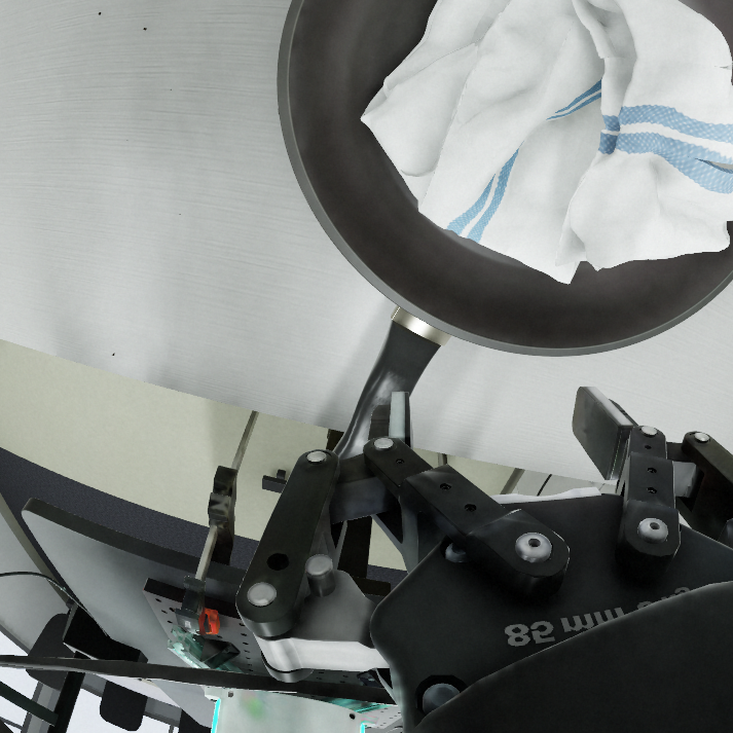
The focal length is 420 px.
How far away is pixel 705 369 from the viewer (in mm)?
295

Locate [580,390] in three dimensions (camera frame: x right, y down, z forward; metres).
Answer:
(0.083, 0.009, 0.150)

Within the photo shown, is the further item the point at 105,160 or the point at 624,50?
the point at 105,160

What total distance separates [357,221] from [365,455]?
0.17 m

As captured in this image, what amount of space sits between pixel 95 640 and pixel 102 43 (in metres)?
0.70

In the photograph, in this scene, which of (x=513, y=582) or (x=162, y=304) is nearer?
(x=513, y=582)

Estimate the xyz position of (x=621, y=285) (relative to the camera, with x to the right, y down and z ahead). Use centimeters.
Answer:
(17.8, -6.0, 25.6)

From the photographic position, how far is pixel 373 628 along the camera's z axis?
0.211 feet

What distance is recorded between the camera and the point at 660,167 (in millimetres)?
151

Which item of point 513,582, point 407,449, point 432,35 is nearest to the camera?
point 513,582

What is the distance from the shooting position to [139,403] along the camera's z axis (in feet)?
5.39

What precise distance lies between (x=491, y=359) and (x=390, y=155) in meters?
0.18

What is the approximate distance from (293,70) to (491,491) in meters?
1.76

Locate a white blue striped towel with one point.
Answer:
(653,173)

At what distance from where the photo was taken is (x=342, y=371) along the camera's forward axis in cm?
33.8

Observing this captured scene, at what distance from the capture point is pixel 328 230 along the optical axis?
22.0 centimetres

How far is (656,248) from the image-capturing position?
17.8 cm

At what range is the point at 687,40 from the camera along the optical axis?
0.289 feet
